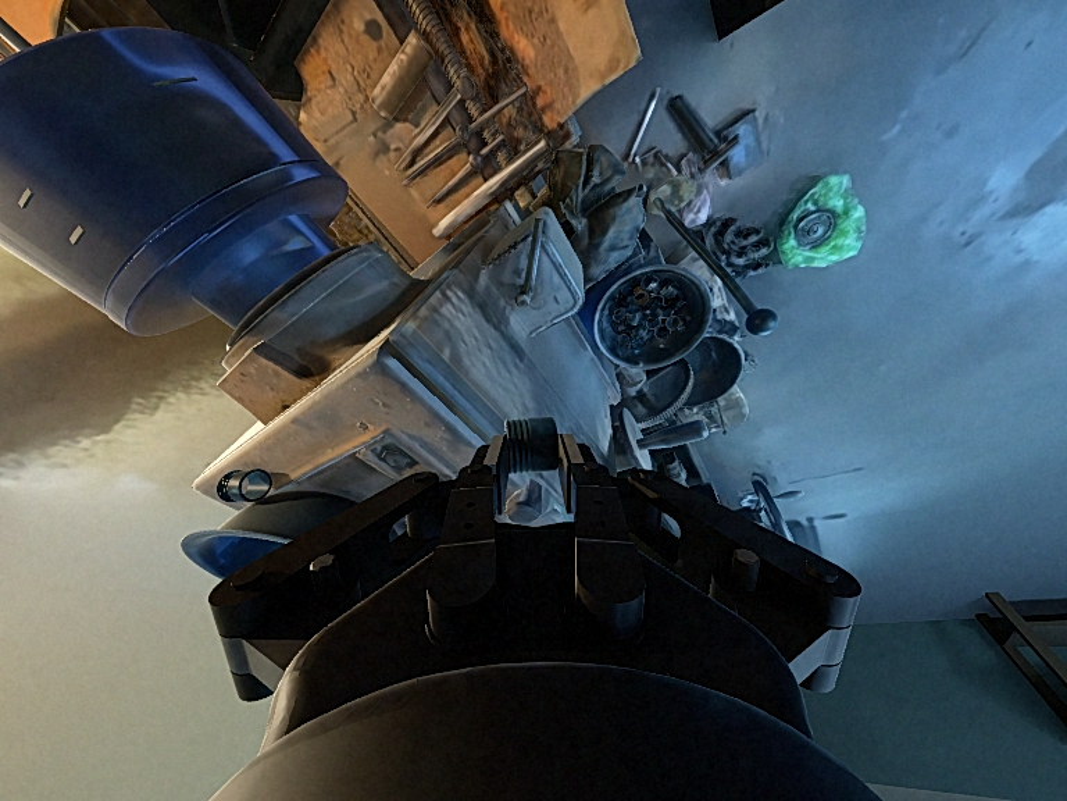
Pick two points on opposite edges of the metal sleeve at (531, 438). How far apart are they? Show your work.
Real size ≈ 2.8 cm
Opposite edges: (530, 417), (534, 472)
Apparent size = √((534 - 530)² + (472 - 417)²) = 55 px
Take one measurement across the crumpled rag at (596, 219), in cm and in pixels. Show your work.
Real size ≈ 13.0 cm
Opposite edges: (558, 202), (637, 238)
Apparent size = √((637 - 558)² + (238 - 202)²) = 87 px
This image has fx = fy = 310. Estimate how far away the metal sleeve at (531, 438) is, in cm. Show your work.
Distance = focal length × real size / apparent size = 310 × 2.8 / 55 = 15.8 cm
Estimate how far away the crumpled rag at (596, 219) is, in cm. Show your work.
Distance = focal length × real size / apparent size = 310 × 13.0 / 87 = 46.3 cm
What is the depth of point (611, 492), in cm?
8.7
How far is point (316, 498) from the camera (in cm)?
28.9
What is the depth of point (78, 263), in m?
0.19
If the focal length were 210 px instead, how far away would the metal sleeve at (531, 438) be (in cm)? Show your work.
Distance = focal length × real size / apparent size = 210 × 2.8 / 55 = 10.7 cm
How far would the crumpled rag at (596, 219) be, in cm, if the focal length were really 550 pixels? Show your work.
Distance = focal length × real size / apparent size = 550 × 13.0 / 87 = 82.2 cm
